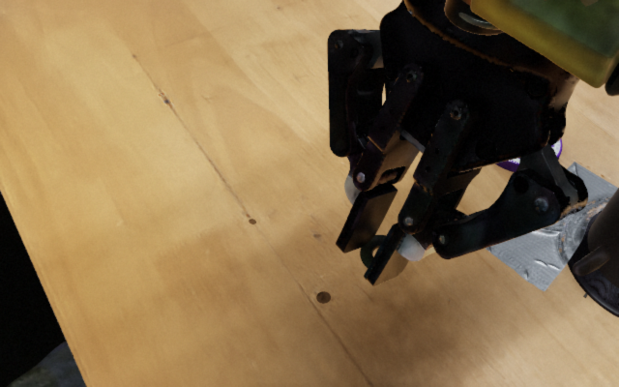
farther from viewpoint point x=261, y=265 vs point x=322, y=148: Point x=322, y=148.
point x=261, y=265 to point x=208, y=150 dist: 11 centimetres.
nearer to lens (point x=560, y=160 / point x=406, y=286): Point x=406, y=286.
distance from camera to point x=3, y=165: 45 centimetres.
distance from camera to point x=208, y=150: 47 centimetres.
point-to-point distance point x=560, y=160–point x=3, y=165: 44 centimetres.
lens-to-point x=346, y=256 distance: 41 centimetres.
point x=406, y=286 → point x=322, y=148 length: 14 centimetres.
